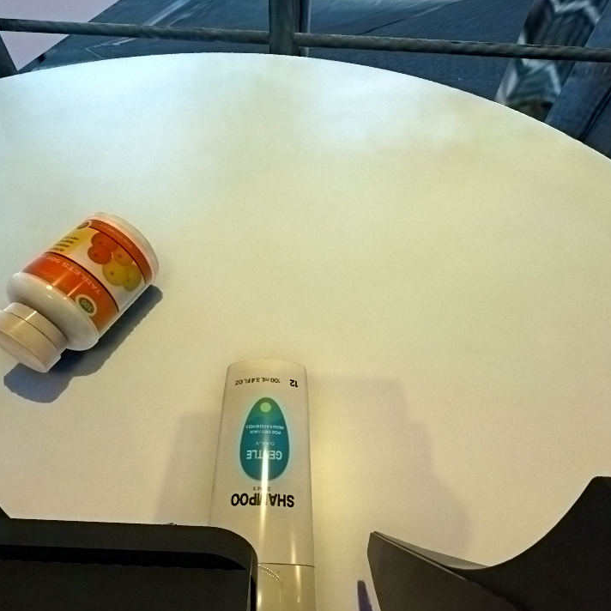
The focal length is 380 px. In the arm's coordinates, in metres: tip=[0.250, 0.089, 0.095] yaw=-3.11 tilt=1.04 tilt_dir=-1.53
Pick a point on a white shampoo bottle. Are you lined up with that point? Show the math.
White shampoo bottle: at (256, 496)
Going straight down, the gripper lands at: (273, 538)
Gap right in the picture ~ -0.008 m
Gap up in the picture ~ 0.016 m
Picture right, in the arm's axes = (cos(yaw), sin(yaw)) = (cos(-3.11), sin(-3.11)) = (-1.000, -0.032)
Picture up, in the arm's axes = (-sin(yaw), cos(yaw)) = (0.032, -1.000)
Move = gap right * picture right + gap up * picture up = -0.008 * (-1.000, -0.032) + 0.016 * (0.032, -1.000) = (0.009, -0.016) m
Target = tip + move = (0.250, 0.089) + (0.009, -0.016) = (0.259, 0.073) m
Distance to move = sqrt(0.009**2 + (-0.016)**2) = 0.018 m
Lined up (within 0.02 m)? 0.018 < 0.02, so yes
